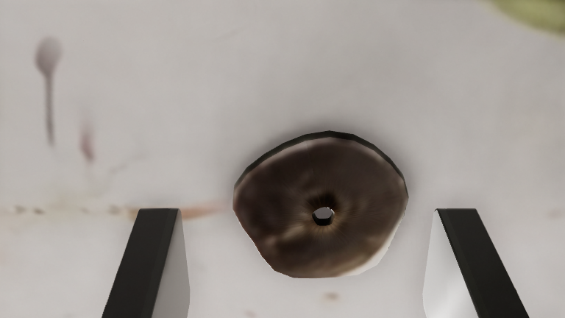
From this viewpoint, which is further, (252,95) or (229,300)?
(229,300)

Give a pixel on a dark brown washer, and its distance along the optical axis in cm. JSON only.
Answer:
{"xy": [279, 209], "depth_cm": 11.7}

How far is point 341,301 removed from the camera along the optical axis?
5.26 inches

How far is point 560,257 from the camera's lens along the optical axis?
12.7 centimetres

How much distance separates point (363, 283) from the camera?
0.430 feet

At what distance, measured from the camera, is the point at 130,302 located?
3.30 inches

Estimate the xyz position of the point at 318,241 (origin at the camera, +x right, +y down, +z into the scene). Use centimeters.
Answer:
(0.7, 1.6, 12.1)

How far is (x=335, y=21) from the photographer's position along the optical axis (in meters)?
0.10

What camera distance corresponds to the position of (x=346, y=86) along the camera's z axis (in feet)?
0.35

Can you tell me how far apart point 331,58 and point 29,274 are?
0.257ft

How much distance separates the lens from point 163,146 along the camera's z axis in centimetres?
11.4

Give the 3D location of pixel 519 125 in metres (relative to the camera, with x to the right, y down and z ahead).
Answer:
(0.043, -0.006, 0.112)

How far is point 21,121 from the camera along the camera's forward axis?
0.11 metres

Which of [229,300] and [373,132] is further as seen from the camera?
[229,300]

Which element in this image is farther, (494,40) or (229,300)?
(229,300)

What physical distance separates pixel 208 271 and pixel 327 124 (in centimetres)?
4.2

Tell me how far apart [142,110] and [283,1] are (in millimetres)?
32
